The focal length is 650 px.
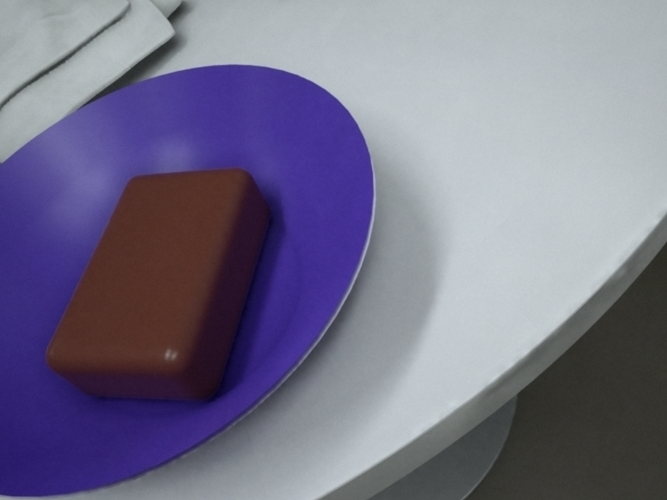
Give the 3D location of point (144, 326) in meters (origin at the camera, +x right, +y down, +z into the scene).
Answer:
(-0.070, 0.028, 0.246)

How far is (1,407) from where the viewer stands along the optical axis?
0.847 feet

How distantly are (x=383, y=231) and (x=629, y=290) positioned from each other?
0.88 metres

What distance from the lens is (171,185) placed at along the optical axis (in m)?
0.29

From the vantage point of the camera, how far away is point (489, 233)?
271 millimetres

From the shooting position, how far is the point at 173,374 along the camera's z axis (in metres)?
0.24

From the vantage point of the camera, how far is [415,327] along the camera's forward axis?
255 mm

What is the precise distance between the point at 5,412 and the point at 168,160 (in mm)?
135

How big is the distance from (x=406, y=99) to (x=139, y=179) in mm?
140

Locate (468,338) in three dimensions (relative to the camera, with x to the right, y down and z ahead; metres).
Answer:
(0.051, 0.034, 0.245)

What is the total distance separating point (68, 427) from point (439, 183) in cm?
18.3

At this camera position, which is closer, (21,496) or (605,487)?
(21,496)

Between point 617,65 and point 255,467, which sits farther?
point 617,65

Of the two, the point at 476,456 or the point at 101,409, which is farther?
the point at 476,456

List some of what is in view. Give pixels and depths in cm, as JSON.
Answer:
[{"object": "reddish-brown block", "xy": [177, 314], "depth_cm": 24.5}]

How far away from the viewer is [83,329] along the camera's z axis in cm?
25.5

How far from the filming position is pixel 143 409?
0.878ft

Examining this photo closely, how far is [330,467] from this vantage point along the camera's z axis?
0.23 m
